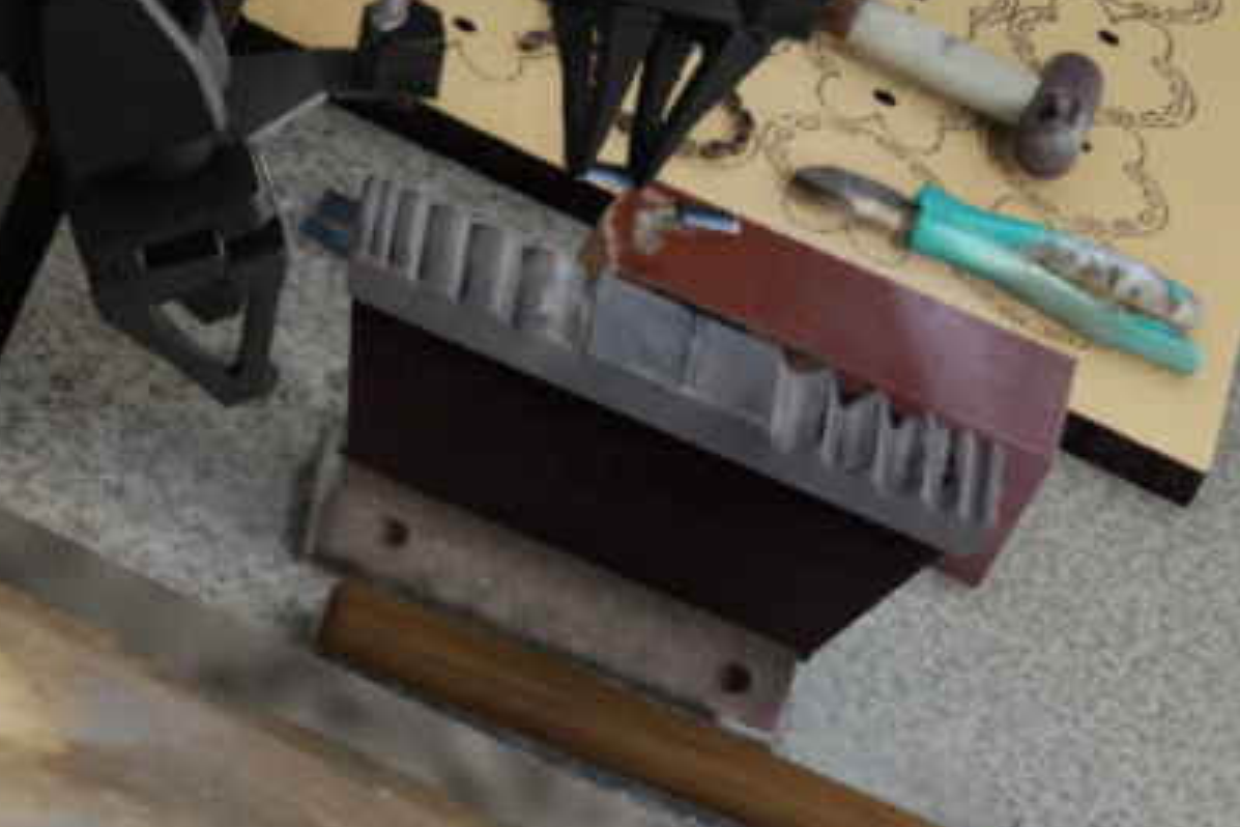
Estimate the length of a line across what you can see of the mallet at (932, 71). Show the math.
Real span ≈ 10.8 cm
Opposite edges: (833, 36), (1090, 128)
Apparent span = sqrt((1090 - 833)^2 + (128 - 36)^2) = 273 px
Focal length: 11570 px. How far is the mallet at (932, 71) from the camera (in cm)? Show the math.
Distance from the camera = focal length * real span / apparent span = 11570 * 10.8 / 273 = 457.7 cm
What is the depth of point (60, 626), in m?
4.087
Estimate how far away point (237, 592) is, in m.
4.099
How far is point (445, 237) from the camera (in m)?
4.128
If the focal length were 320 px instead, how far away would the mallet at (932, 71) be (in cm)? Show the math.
Distance from the camera = focal length * real span / apparent span = 320 * 10.8 / 273 = 12.7 cm
